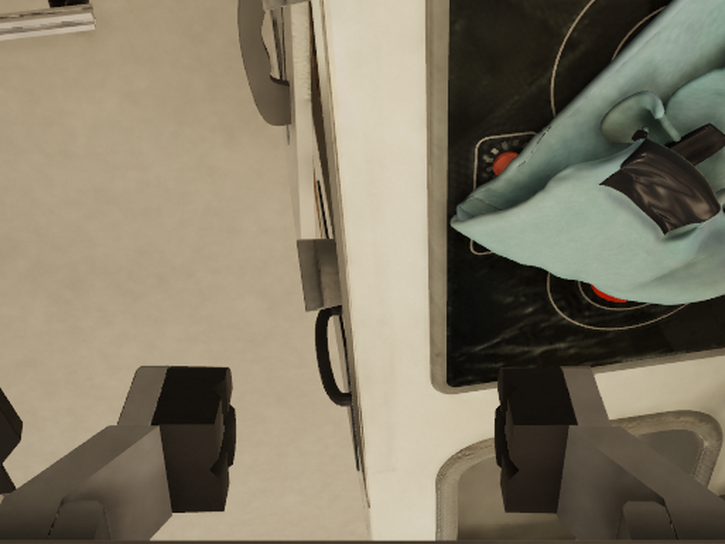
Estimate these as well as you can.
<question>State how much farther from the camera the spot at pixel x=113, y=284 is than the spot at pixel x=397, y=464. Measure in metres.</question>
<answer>About 0.79 m.</answer>
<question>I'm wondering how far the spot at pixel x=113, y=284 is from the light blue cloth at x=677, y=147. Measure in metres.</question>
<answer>Close to 1.08 m.</answer>
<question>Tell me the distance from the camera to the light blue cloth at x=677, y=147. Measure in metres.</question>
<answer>Its depth is about 0.40 m.</answer>
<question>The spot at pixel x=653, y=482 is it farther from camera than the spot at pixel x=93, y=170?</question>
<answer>No.</answer>
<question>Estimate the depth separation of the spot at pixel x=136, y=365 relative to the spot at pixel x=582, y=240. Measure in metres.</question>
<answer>Close to 1.07 m.</answer>
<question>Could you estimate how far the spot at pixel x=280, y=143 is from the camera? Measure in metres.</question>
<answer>Roughly 1.23 m.</answer>
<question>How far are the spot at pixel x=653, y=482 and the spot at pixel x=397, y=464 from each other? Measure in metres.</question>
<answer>approx 0.45 m</answer>
